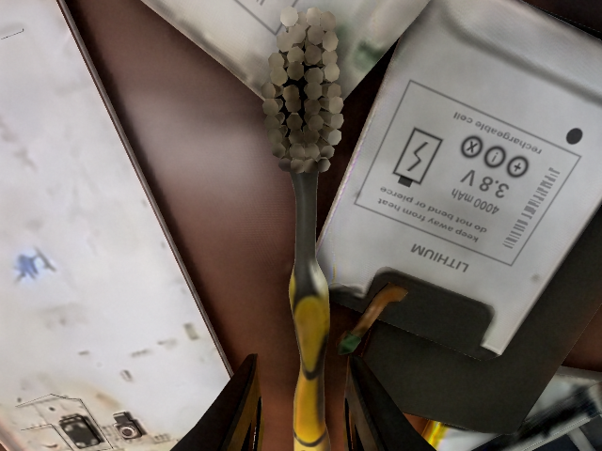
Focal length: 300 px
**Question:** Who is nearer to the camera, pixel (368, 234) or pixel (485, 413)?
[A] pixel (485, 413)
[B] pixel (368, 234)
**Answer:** [B] pixel (368, 234)

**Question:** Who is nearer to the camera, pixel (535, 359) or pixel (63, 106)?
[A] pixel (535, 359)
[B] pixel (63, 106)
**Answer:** [B] pixel (63, 106)

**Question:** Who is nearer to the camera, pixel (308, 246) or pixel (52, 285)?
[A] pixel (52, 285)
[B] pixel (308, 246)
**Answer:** [B] pixel (308, 246)

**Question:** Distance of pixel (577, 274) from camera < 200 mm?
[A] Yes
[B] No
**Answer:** [A] Yes

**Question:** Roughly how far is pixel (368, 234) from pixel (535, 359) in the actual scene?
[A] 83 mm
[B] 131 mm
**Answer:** [A] 83 mm

